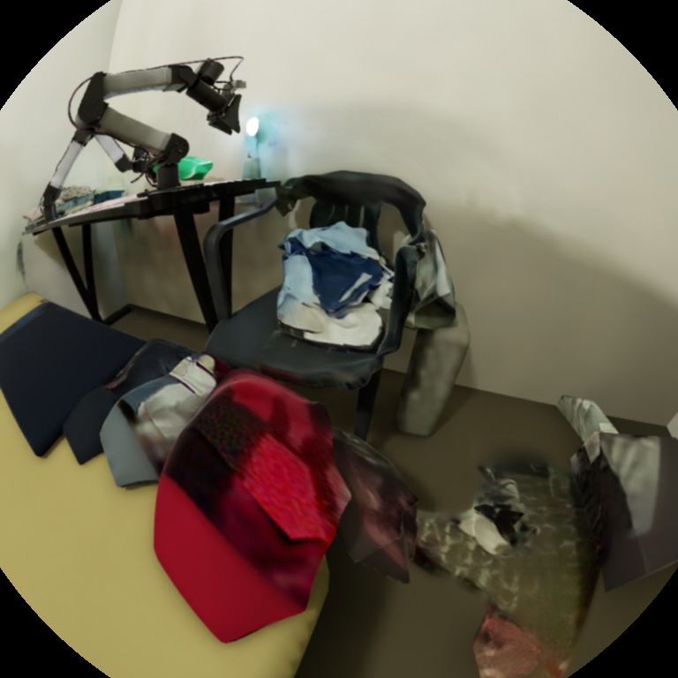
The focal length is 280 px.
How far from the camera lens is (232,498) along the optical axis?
0.26 metres

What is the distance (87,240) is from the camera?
1.06 meters

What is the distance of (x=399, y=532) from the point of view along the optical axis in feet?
1.13

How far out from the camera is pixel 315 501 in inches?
11.29

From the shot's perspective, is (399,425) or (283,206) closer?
(283,206)

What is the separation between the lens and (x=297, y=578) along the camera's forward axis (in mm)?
210

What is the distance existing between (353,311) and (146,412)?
51.5cm

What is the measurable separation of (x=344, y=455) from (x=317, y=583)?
215 mm

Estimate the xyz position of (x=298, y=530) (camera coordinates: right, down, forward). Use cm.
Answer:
(-4.3, 20.5, 25.2)

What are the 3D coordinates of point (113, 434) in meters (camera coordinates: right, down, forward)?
(-0.334, 0.142, 0.306)

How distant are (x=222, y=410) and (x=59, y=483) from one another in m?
0.33

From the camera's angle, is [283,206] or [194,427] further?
[283,206]

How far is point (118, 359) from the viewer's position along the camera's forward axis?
464mm

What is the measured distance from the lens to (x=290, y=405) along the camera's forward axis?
0.42 m

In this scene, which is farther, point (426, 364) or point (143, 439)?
point (426, 364)

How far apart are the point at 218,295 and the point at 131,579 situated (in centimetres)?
63.2

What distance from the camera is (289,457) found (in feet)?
1.06
